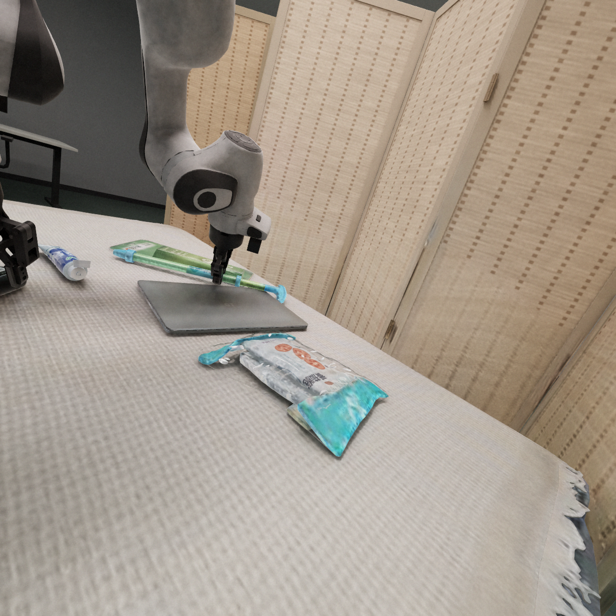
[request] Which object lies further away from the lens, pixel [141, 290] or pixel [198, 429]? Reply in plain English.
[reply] Pixel [141, 290] lies farther out.
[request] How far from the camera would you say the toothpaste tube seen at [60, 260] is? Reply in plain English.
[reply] I'd estimate 567 mm.
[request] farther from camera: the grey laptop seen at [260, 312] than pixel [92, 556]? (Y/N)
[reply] Y
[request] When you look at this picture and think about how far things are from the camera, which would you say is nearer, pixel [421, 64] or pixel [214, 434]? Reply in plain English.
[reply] Pixel [214, 434] is closer to the camera.
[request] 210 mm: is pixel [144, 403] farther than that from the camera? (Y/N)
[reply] Y
